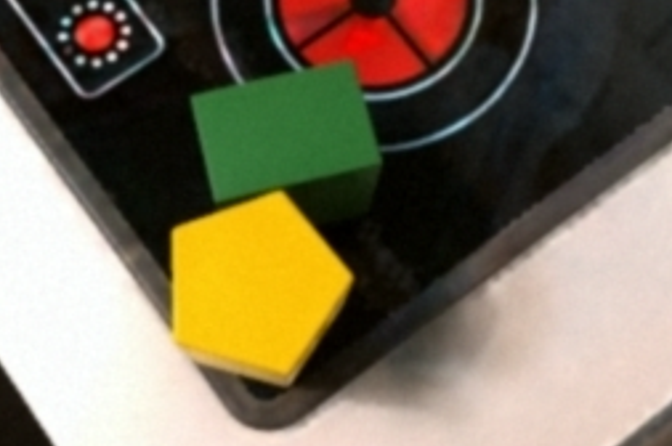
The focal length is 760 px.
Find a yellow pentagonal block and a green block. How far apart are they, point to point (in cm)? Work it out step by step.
Yellow pentagonal block: pixel (235, 319), depth ≈ 16.1 cm
Green block: pixel (341, 157), depth ≈ 16.8 cm
Gap across the image ≈ 4.2 cm
Depth gap = 16.8 − 16.1 = 0.7 cm
Total distance = √(gap across the image² + depth gap²) = √(4.2² + 0.7²) = 4.3 cm
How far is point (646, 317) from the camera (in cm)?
20.4
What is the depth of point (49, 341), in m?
0.20
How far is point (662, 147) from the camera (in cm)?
20.9
